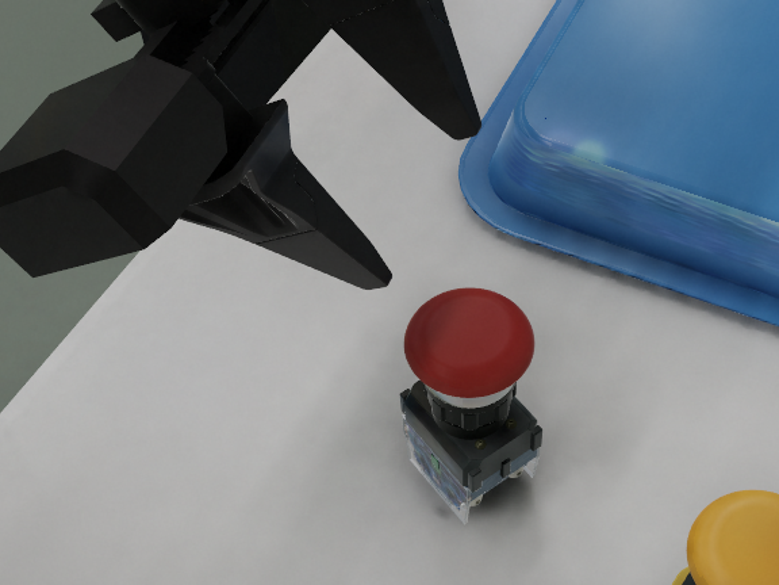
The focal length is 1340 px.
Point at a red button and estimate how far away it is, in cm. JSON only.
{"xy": [464, 364], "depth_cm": 39.3}
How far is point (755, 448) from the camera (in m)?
0.47
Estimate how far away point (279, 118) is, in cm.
33.2
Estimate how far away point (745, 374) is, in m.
0.49
